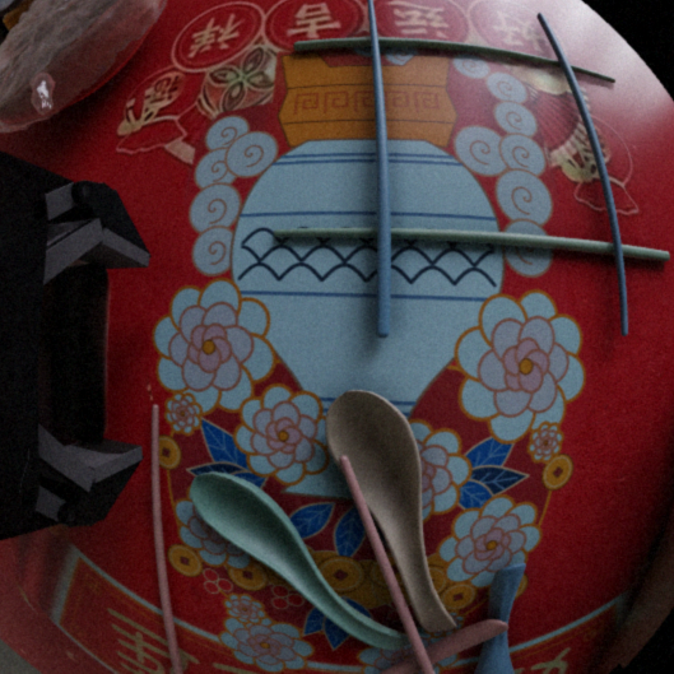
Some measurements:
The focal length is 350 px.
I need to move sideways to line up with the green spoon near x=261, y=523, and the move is 0.06 metres to the right.
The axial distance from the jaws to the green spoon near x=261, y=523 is 0.01 metres.
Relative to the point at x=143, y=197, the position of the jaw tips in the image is lower.
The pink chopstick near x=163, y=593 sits 0.15 metres from the gripper's fingertips.
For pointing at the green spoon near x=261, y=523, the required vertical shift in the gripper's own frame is down.
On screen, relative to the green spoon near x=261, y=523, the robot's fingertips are higher.
